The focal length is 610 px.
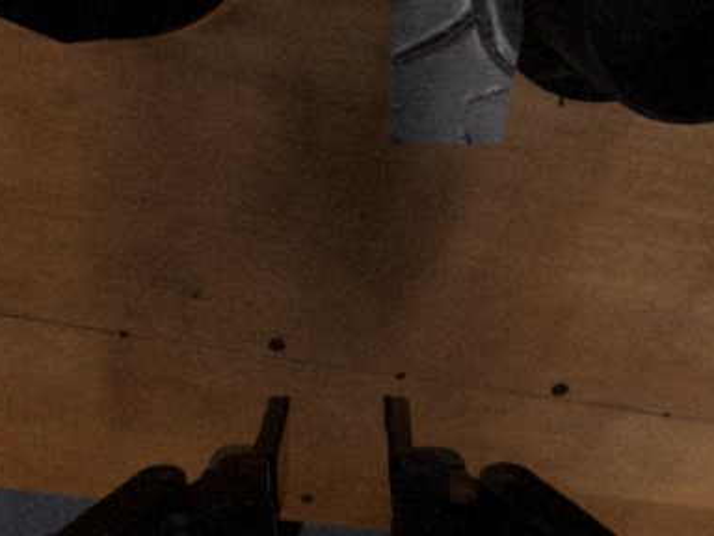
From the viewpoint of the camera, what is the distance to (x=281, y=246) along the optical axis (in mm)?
284

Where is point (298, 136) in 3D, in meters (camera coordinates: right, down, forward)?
(-0.025, -0.055, 0.254)

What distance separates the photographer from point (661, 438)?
36.8cm

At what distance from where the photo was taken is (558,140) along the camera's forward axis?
0.850 feet

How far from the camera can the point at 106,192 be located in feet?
0.871

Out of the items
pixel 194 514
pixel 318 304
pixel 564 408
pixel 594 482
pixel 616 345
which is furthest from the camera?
pixel 594 482

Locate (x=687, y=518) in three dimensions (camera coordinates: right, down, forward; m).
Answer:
(0.222, 0.168, 0.415)

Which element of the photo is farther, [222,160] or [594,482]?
[594,482]

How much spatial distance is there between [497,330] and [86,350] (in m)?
0.214

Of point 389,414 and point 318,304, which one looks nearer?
point 389,414

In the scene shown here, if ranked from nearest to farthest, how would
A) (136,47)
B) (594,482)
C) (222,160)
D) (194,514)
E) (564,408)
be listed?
(194,514) < (136,47) < (222,160) < (564,408) < (594,482)

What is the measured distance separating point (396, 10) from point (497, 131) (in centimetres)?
6.5

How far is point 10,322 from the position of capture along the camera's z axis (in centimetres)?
30.4

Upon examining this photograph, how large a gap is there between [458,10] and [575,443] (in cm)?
26.3

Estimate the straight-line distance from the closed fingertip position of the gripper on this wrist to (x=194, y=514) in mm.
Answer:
64

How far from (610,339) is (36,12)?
299mm

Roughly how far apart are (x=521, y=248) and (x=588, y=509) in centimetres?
21.8

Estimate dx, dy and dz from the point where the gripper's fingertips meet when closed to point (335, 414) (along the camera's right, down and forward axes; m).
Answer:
(-0.006, 0.034, 0.153)

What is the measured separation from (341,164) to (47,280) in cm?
15.3

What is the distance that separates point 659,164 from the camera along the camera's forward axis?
0.267m

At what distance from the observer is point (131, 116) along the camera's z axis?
24.7 centimetres

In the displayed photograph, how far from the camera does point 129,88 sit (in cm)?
24.0

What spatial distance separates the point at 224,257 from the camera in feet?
0.940

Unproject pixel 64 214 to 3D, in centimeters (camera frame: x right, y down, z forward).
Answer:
(-13.1, -2.4, 27.1)

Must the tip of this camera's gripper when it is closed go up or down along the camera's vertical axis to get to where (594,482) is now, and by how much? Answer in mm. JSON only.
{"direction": "down", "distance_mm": 87}

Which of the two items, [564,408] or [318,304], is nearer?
[318,304]

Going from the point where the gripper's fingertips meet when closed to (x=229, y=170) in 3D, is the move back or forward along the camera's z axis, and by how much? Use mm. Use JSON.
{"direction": "forward", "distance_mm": 67}
